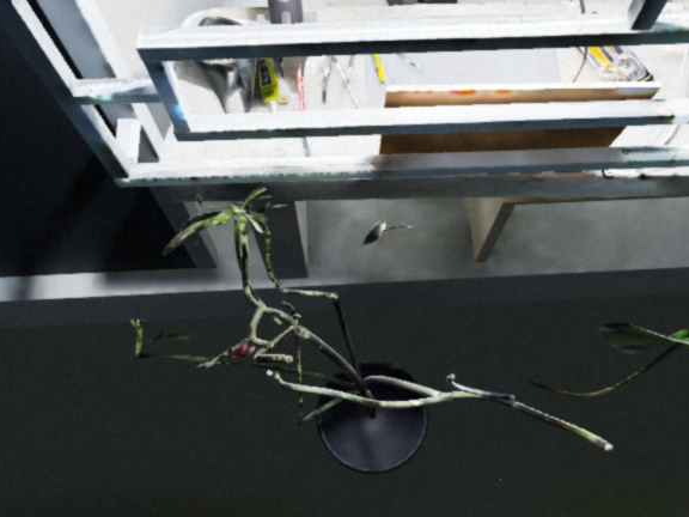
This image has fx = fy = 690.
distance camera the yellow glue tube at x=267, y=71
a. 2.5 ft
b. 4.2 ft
b
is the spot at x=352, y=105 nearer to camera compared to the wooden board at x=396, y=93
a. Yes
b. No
b
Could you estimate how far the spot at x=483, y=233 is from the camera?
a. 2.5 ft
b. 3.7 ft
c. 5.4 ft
c
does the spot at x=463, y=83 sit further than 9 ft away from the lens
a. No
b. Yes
a
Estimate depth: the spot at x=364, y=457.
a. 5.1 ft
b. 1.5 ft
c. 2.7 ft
a
